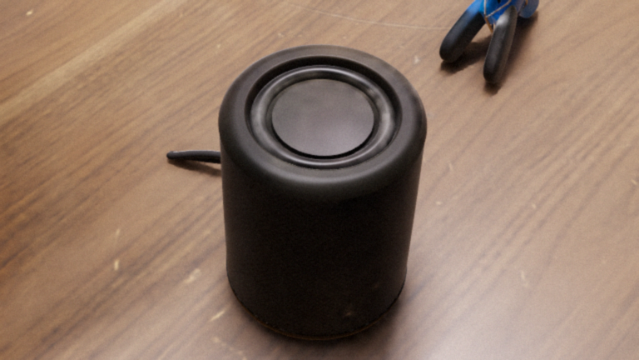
<question>Distance, the blue bag clip located at (x=510, y=8) to the black speaker located at (x=339, y=124) in meters?</question>
<answer>0.182m.</answer>
<question>If you measured straight from pixel (x=452, y=103) to pixel (x=131, y=5) with a ruler, what would you get in meters?</question>
<answer>0.184m.</answer>
<question>What is the Euclidean distance between pixel (x=66, y=18) and pixel (x=482, y=311) in meters?</question>
<answer>0.277m.</answer>
